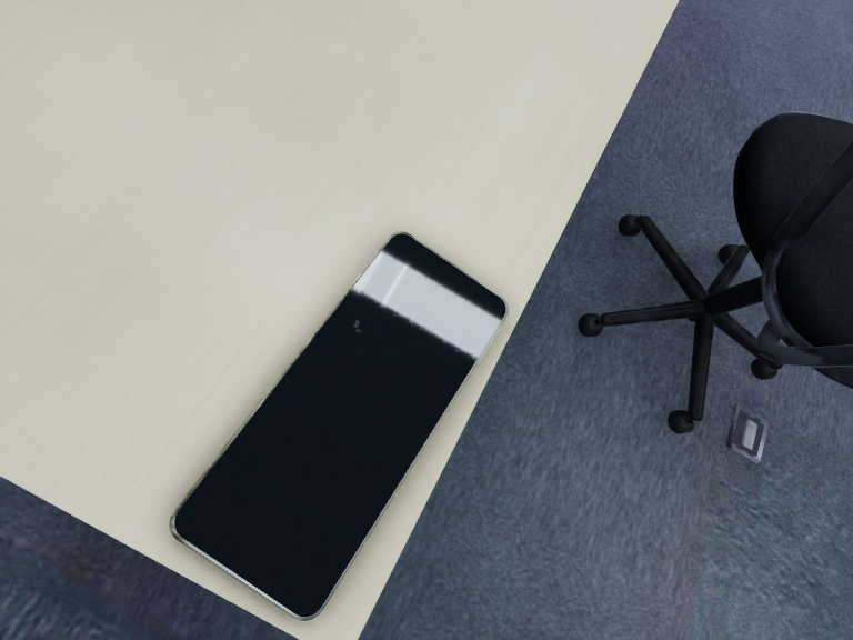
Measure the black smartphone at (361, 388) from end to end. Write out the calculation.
Physical size ≈ 16.1 cm
Endpoints: (235, 579), (448, 260)
Size in pixels = √((448 - 235)² + (579 - 260)²) = 384 px
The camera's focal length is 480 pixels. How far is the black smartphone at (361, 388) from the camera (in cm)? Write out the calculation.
Depth = focal length · physical size / size in pixels = 480 · 16.1 / 384 = 20.1 cm
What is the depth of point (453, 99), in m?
0.275
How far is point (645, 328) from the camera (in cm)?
114.6
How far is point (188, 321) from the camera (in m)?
0.210
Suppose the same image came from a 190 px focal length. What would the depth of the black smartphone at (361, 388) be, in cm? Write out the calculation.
Depth = focal length · physical size / size in pixels = 190 · 16.1 / 384 = 8.0 cm
